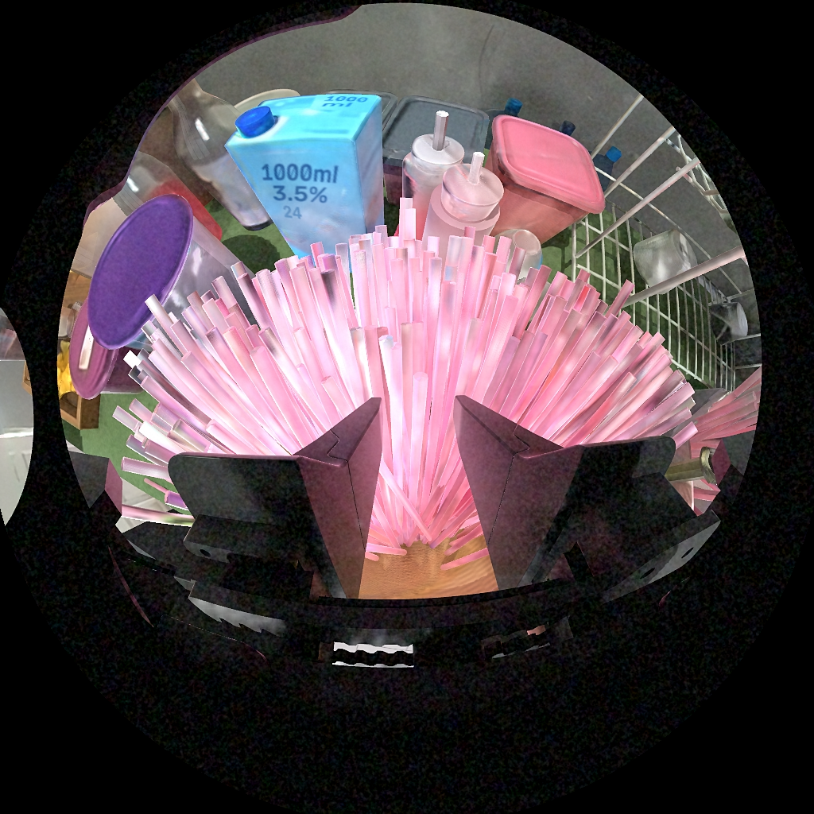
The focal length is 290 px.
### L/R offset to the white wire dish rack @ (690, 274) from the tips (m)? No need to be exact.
For the white wire dish rack @ (690, 274): 0.18 metres to the right.

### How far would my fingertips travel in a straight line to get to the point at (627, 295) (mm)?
139 millimetres.

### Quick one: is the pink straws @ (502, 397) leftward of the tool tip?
No

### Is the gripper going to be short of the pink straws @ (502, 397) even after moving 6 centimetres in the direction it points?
No

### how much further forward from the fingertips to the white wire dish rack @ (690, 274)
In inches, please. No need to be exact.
It's 1 inch.

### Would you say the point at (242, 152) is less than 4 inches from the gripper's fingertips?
No

